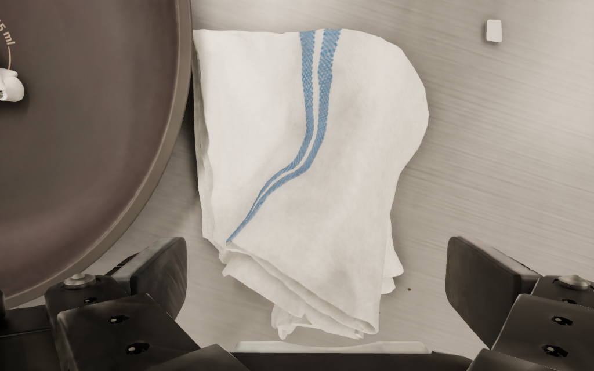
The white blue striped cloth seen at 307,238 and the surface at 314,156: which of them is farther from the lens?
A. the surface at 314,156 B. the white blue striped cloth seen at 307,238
A.
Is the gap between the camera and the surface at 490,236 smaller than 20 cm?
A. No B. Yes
A.
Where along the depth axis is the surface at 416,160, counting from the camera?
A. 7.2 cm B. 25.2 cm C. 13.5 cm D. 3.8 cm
B.
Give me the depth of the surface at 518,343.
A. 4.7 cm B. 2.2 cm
A.
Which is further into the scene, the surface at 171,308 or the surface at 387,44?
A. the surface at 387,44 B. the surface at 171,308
A.
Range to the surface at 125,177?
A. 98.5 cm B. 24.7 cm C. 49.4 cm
B.
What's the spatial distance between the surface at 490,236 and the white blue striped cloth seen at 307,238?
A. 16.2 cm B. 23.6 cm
A.
